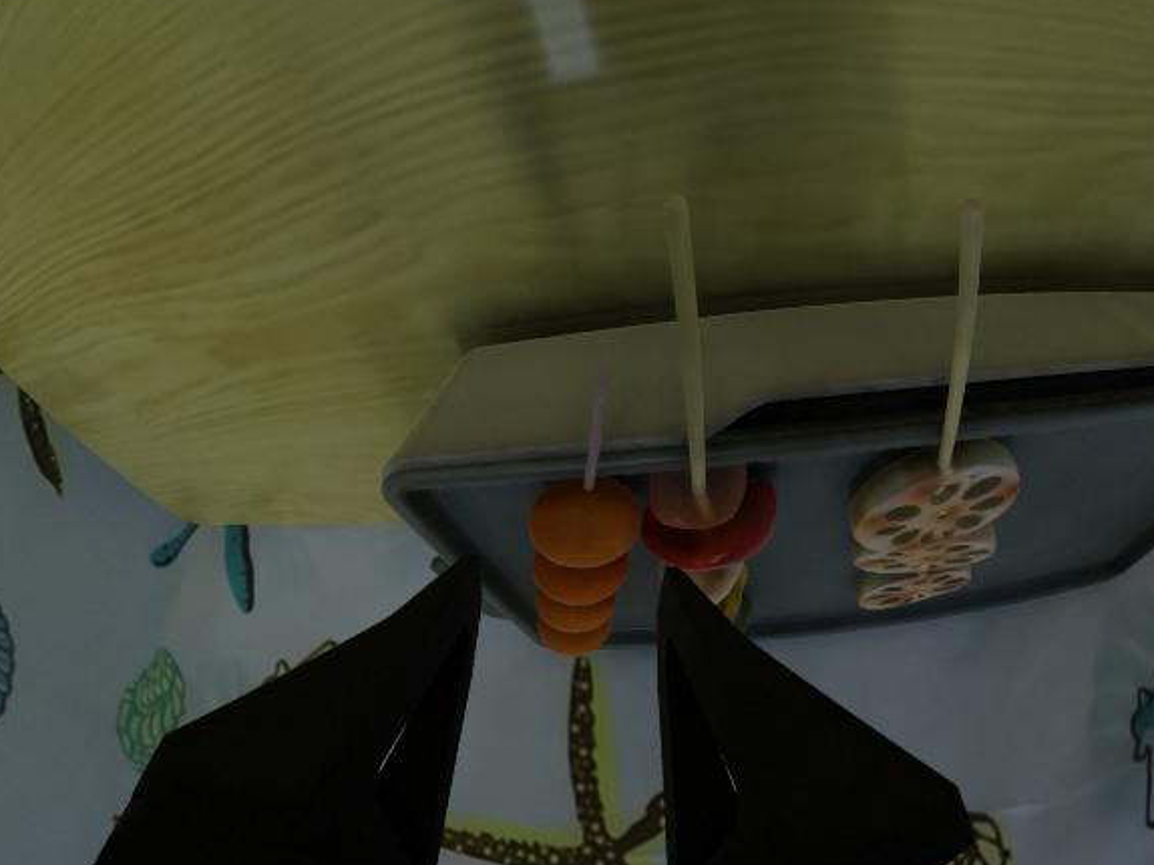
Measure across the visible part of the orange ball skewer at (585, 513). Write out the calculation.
Real size ~ 3.0 cm
Endpoints: (536, 498), (641, 530)
Size in the image = sqrt((641 - 536)**2 + (530 - 498)**2) = 110 px
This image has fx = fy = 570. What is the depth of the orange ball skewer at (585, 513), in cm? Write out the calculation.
Distance from the camera = focal length * real size / size in the image = 570 * 3.0 / 110 = 15.5 cm
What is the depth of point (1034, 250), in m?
0.153
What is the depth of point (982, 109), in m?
0.118
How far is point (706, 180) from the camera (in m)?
0.154
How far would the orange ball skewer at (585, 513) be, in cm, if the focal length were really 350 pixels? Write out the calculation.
Distance from the camera = focal length * real size / size in the image = 350 * 3.0 / 110 = 9.5 cm
